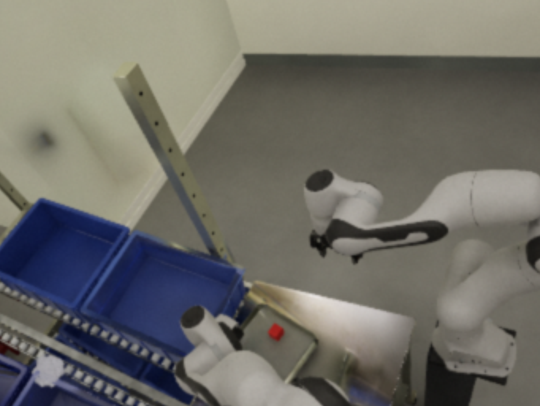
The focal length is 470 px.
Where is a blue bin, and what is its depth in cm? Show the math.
Position in the image: (70, 270)
Opposite edges: (35, 299), (74, 207)
Apparent size = √((74 - 35)² + (299 - 207)²) = 100 px
True size ≈ 38.6 cm
Depth = focal length × true size / apparent size = 470 × 38.6 / 100 = 181.4 cm
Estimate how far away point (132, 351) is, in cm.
171.6
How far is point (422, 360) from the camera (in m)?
2.122
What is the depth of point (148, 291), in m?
1.821
